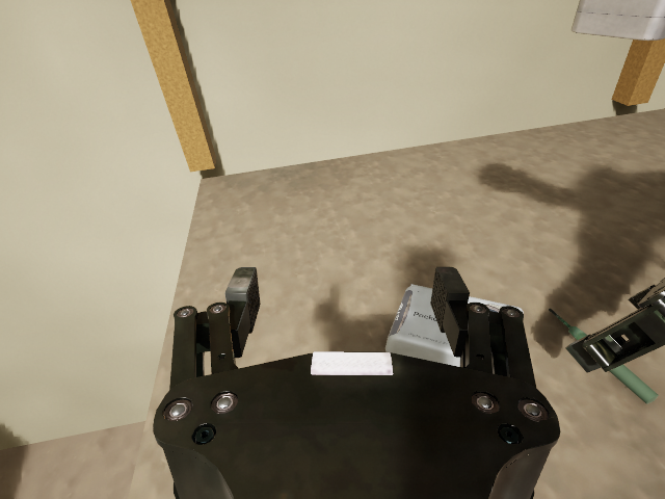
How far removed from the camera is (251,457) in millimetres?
75

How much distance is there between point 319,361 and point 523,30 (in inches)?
28.13

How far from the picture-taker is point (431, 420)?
8.3 cm

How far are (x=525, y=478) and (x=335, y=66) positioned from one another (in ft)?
2.030

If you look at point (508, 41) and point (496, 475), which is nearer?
point (496, 475)

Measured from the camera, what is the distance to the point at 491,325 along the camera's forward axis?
0.123 m

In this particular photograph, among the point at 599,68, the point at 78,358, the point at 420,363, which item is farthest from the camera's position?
the point at 78,358

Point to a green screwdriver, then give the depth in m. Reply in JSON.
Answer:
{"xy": [624, 373], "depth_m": 0.273}

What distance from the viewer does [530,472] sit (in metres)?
0.082

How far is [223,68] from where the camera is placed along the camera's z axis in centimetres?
57.4

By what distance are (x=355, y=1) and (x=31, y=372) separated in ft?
3.421

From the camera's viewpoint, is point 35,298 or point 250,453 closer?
point 250,453

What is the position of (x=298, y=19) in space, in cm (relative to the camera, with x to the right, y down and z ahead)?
(-4.9, -33.5, 55.2)

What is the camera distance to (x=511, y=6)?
590 millimetres

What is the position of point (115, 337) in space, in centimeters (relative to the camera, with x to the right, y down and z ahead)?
(-49.6, 20.1, 86.9)

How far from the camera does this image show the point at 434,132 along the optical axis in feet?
2.283

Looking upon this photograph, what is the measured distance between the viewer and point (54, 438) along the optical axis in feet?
3.475

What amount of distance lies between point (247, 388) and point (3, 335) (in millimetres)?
1004
